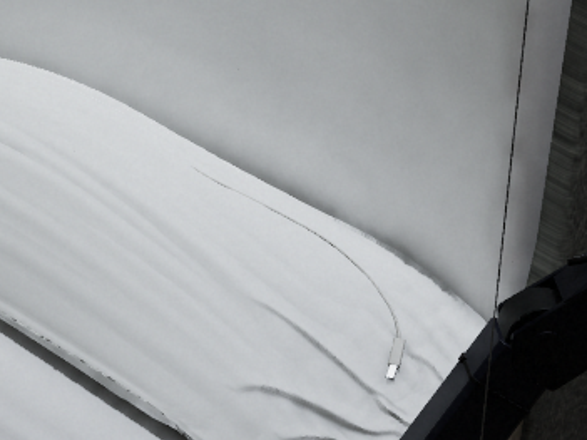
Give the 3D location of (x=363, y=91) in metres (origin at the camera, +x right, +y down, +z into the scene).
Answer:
(0.063, -0.115, 4.513)

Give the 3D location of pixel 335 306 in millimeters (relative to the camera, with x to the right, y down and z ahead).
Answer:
(37, 77, 4468)

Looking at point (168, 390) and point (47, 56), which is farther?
point (47, 56)

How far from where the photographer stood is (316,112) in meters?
4.568

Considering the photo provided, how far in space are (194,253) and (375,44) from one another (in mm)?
245

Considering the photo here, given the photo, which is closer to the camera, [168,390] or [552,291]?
[552,291]

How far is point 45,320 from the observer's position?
4498mm

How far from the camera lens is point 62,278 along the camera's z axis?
450.3 cm

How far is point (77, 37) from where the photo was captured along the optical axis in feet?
15.659

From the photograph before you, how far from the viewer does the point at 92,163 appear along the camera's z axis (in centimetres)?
456.2

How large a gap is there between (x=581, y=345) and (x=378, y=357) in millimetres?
439

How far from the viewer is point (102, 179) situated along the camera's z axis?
14.918 feet

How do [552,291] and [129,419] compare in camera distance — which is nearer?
[552,291]

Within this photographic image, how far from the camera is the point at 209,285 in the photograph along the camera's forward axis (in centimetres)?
447.0

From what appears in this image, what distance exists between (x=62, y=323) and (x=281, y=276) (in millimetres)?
199

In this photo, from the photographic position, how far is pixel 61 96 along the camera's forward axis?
4.652m

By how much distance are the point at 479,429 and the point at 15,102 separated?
0.756 meters
